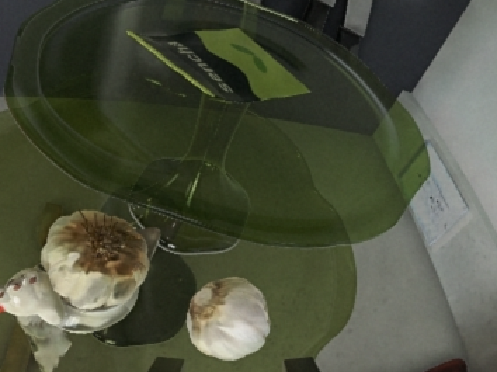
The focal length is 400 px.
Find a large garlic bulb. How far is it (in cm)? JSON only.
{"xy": [94, 273], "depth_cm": 16.5}
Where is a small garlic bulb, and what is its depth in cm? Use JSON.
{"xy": [243, 322], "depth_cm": 19.3}
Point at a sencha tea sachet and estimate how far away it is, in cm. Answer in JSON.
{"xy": [247, 76], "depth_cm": 17.5}
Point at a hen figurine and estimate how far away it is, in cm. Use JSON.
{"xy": [35, 284], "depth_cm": 15.9}
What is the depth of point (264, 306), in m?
0.210
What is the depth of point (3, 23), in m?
0.363
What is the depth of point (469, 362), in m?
0.410
